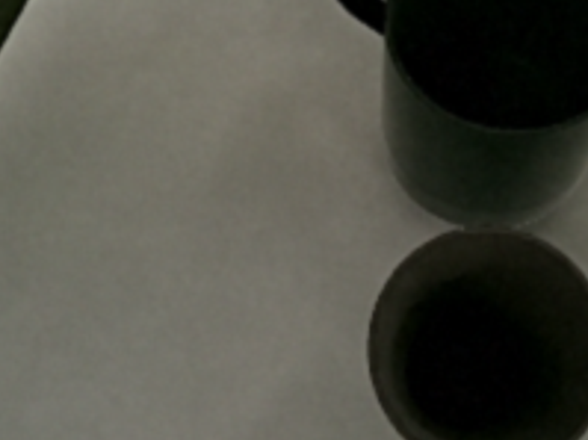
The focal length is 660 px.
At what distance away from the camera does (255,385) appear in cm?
36.0

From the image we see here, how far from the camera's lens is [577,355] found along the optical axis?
221mm

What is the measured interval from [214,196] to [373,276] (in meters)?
0.101

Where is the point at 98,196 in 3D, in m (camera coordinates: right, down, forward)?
(-0.104, -0.015, 0.405)

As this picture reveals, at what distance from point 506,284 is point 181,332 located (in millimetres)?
182

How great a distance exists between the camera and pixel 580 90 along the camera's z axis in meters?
0.344

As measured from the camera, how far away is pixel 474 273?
0.858ft

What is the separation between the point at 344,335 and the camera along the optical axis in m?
0.357

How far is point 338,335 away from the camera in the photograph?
35.8 centimetres

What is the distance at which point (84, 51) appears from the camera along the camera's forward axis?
434mm

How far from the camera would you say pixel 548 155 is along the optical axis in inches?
10.09

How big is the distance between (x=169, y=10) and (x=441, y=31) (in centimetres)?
17.7

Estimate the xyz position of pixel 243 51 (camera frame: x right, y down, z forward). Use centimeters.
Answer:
(-2.9, -10.4, 41.4)
